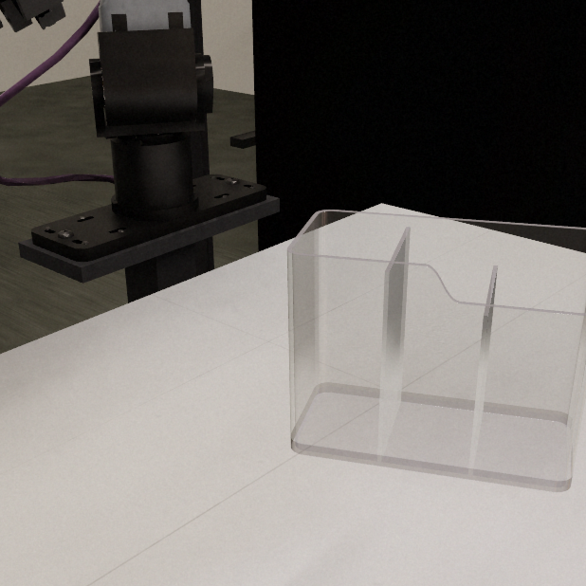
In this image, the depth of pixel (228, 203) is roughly 742 mm.
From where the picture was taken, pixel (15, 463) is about 413 mm away.
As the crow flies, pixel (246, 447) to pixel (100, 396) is 93 mm.
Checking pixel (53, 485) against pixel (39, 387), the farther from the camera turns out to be pixel (39, 387).
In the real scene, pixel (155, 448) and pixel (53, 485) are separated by 51 mm, point to point.
